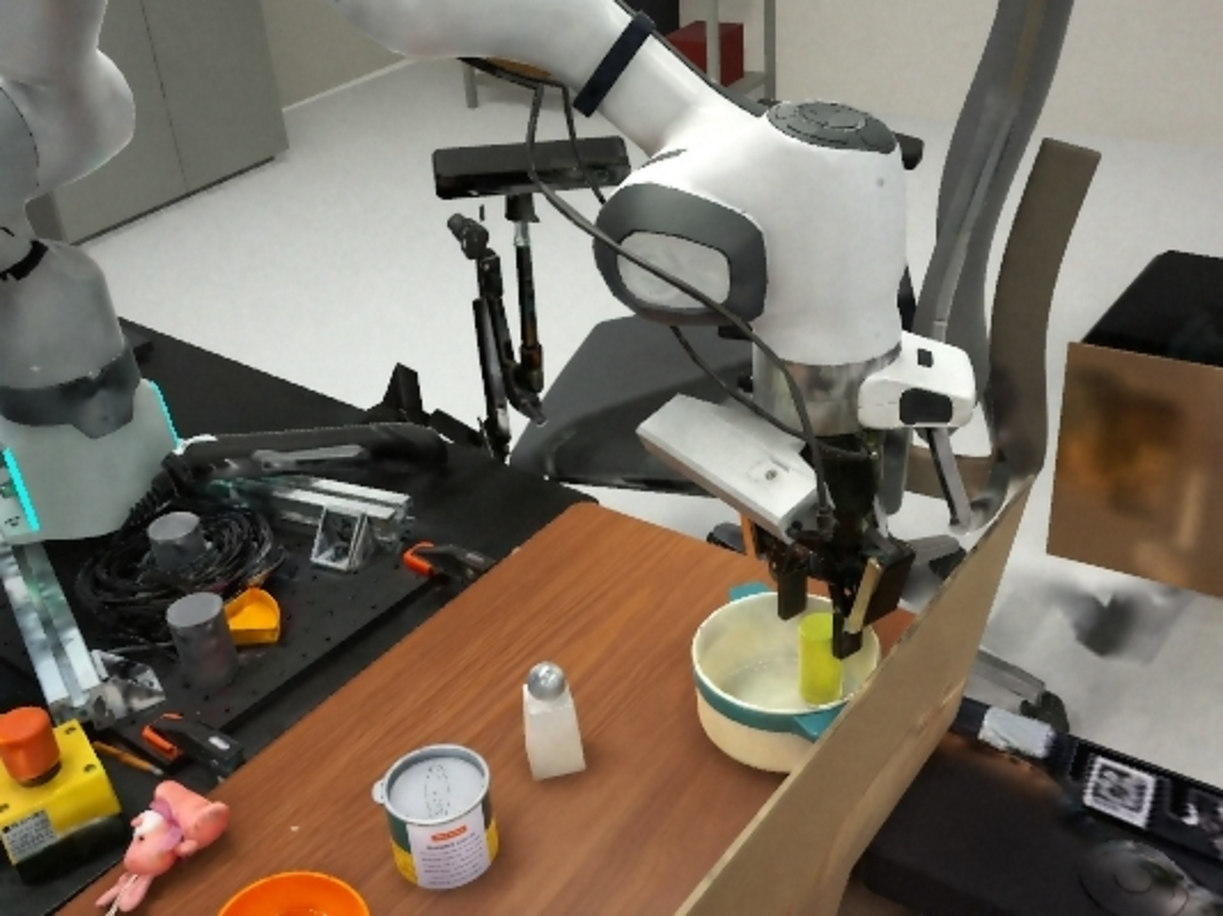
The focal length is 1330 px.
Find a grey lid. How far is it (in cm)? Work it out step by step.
Location: (414, 779)
Edge pixels: (380, 803), (488, 767)
Apparent size = √((488 - 380)² + (803 - 767)²) = 114 px
Real size ≈ 6.7 cm
Distance from the camera = focal length · real size / apparent size = 1330 · 6.7 / 114 = 78.2 cm
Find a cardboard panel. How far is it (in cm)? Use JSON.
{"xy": [840, 818], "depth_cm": 78.9}
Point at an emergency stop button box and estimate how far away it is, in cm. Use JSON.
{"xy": [40, 779], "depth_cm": 89.3}
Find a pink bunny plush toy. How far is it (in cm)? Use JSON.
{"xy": [170, 829], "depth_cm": 82.9}
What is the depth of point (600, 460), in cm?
171.3
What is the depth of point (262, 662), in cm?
106.3
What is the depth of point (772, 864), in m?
0.686
